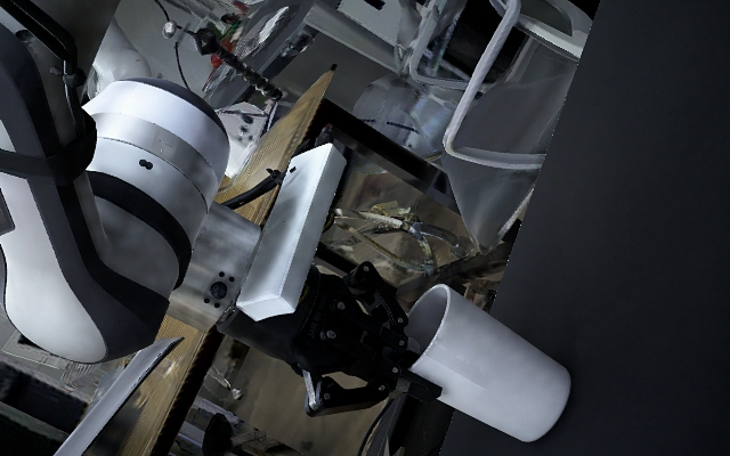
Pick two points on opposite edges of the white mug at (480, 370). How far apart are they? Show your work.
Real size ~ 7.6 cm
Edges: (454, 408), (509, 328)
Size in the image = sqrt((509 - 454)**2 + (408 - 328)**2) = 97 px
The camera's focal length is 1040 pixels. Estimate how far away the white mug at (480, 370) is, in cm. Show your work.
Depth = focal length * real size / size in the image = 1040 * 7.6 / 97 = 81.5 cm
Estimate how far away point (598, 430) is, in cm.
76.5
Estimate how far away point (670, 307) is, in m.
0.77
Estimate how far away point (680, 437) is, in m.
0.68
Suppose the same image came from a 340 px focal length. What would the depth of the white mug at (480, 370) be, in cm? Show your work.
Depth = focal length * real size / size in the image = 340 * 7.6 / 97 = 26.6 cm
